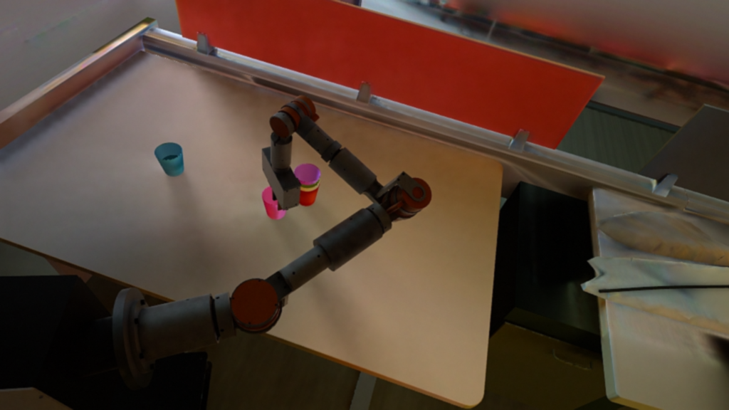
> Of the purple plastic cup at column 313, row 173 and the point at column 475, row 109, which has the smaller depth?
the purple plastic cup at column 313, row 173
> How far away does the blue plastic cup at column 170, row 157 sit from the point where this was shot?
approximately 1.20 m
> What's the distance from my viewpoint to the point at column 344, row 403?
approximately 1.55 m
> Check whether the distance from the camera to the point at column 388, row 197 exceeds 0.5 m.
yes
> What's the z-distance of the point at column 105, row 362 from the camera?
approximately 0.65 m
